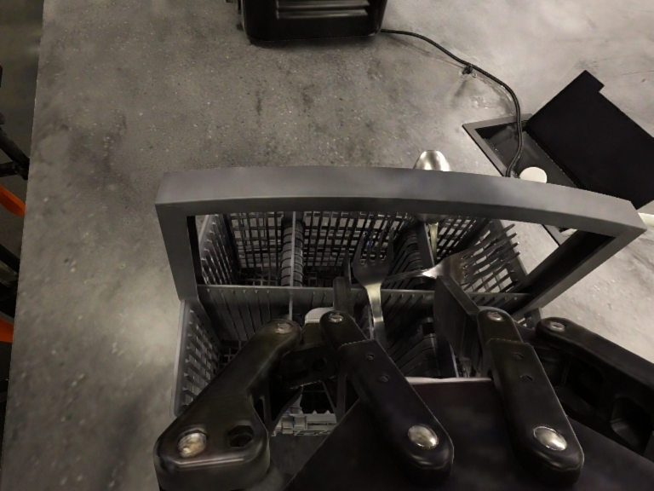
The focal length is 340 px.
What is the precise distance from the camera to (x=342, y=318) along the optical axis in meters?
0.121

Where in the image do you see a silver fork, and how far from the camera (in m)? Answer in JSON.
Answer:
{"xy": [376, 271], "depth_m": 0.207}

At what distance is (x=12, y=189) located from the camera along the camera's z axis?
1.472 meters

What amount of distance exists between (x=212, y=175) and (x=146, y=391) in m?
0.230

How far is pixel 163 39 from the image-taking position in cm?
54.0

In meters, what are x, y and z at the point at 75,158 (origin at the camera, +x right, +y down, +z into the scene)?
(-0.290, -0.101, 0.395)

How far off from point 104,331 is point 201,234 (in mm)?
158

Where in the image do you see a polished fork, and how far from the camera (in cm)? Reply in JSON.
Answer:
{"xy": [456, 271], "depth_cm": 22.8}

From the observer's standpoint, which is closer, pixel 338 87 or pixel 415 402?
pixel 415 402

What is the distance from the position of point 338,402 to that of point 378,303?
0.114 metres

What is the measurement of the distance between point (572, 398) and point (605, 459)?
50 millimetres

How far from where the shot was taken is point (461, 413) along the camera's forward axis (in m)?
0.083

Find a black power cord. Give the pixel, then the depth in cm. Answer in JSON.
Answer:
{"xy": [507, 175], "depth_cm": 45.7}

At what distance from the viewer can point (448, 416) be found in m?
0.082

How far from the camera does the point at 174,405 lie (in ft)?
0.558

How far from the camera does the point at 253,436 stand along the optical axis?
0.252ft

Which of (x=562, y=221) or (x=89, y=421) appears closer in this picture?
(x=562, y=221)

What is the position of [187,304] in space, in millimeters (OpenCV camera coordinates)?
(-82, 35, 200)

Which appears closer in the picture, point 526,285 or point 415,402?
point 415,402

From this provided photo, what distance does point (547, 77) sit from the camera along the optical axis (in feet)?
2.043
